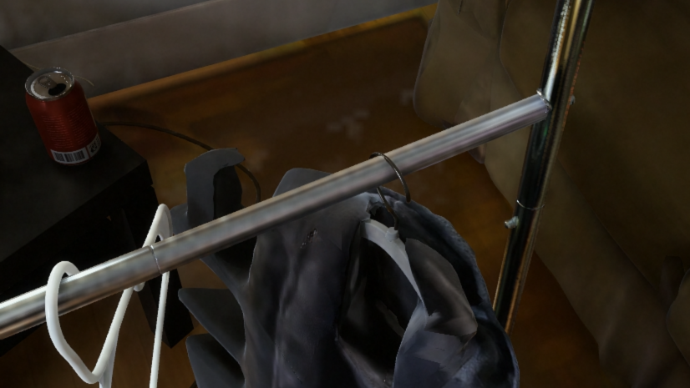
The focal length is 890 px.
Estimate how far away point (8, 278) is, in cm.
106.2
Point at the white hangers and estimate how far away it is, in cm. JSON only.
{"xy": [56, 334], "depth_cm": 52.5}
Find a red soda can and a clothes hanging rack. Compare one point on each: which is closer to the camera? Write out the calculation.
Red soda can: pixel (78, 145), depth ≈ 110.4 cm
Clothes hanging rack: pixel (560, 61), depth ≈ 62.7 cm
Compare the depths: 62.7 < 110.4
Closer to the camera: clothes hanging rack
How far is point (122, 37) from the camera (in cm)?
172.1
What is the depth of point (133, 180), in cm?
115.2
